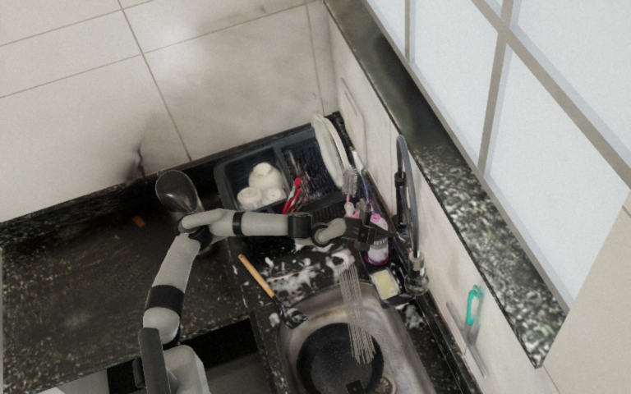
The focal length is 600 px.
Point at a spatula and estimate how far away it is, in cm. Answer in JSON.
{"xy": [294, 317], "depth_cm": 185.2}
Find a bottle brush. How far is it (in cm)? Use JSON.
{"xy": [349, 180], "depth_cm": 187.5}
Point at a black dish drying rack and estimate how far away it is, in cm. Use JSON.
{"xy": [229, 173], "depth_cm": 217.7}
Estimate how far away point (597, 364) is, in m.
0.887
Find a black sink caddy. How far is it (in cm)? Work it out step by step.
Position in the image: (397, 275)
Endpoints: (370, 281), (403, 266)
Size in pixels = sqrt((403 - 370)^2 + (281 - 266)^2) = 36 px
True size ≈ 11.4 cm
Depth = focal length * true size / size in pixels = 600 * 11.4 / 36 = 190.0 cm
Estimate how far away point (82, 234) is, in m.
2.172
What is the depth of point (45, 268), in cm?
210.2
